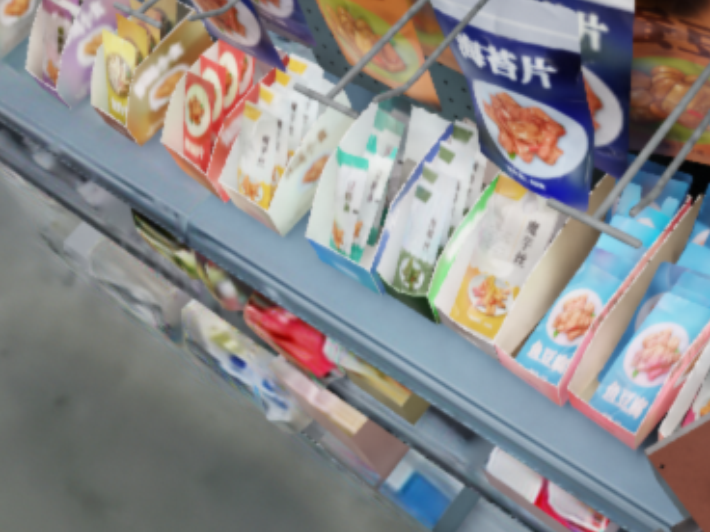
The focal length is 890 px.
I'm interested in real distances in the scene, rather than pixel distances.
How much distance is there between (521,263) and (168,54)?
0.567 m

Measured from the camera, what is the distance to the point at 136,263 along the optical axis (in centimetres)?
180.3

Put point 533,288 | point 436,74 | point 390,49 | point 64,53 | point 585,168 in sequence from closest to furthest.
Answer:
point 585,168 < point 390,49 < point 533,288 < point 436,74 < point 64,53

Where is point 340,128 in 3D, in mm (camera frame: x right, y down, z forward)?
(-16, -157, 1020)

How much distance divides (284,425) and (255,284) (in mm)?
613

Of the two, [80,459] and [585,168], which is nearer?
[585,168]

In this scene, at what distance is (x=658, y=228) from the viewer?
797mm

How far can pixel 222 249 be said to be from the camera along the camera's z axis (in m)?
1.066

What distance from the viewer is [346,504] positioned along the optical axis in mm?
1725

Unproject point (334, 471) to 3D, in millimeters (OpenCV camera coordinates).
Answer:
(-40, 409, 1767)

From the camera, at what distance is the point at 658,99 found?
0.663 metres

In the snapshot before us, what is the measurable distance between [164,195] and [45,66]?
322 mm

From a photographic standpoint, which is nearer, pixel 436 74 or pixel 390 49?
pixel 390 49

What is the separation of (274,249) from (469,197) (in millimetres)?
250

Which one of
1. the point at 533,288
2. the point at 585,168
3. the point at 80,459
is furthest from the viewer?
the point at 80,459

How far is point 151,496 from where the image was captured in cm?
185.8

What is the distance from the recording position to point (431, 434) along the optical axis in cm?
122.0

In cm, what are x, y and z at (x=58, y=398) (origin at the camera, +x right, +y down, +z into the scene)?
(-67.8, 30.3, 206.0)

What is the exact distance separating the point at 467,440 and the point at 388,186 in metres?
0.410

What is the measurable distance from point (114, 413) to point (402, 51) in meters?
1.476

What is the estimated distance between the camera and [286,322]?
4.162 ft

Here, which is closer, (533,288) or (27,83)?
(533,288)

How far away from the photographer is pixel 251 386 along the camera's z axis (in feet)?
5.117
